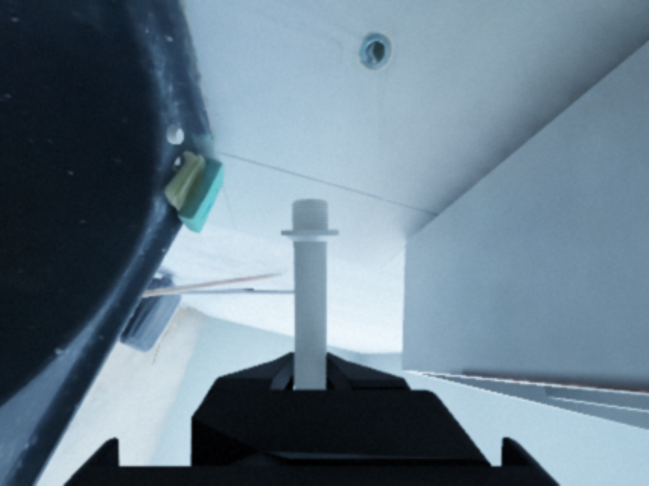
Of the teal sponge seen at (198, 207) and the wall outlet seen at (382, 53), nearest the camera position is the wall outlet.
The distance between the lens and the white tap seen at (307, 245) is 123 millimeters.
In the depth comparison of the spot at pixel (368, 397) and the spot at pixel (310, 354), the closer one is the spot at pixel (368, 397).
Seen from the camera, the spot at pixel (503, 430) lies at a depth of 1485 millimeters.
